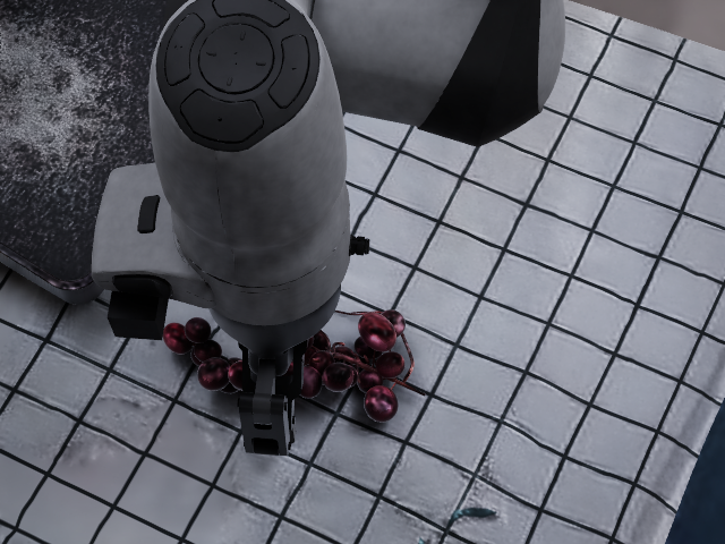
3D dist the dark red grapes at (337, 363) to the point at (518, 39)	293mm
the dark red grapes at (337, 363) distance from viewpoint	884mm
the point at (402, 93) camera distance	676mm
